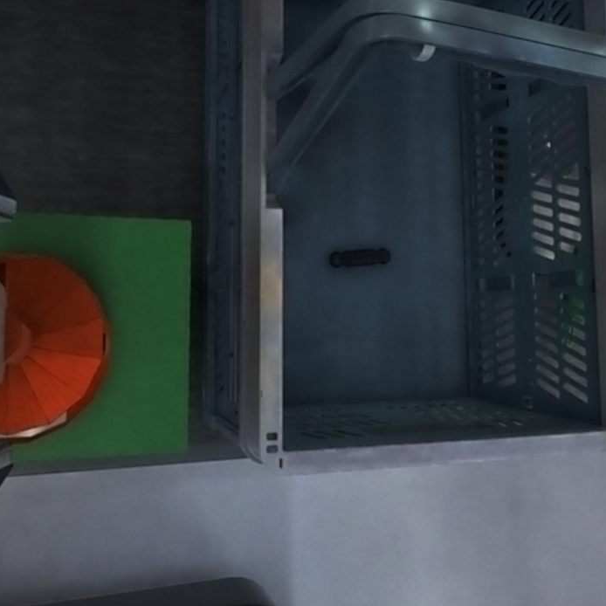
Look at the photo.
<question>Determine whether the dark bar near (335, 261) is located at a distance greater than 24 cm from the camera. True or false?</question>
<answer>true</answer>
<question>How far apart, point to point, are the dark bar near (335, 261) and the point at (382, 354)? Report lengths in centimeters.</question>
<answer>7.3 cm</answer>
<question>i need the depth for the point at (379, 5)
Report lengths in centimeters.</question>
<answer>19.5 cm</answer>
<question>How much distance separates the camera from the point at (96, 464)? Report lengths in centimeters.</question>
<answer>41.6 cm</answer>
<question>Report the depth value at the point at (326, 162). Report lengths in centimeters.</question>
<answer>46.2 cm</answer>
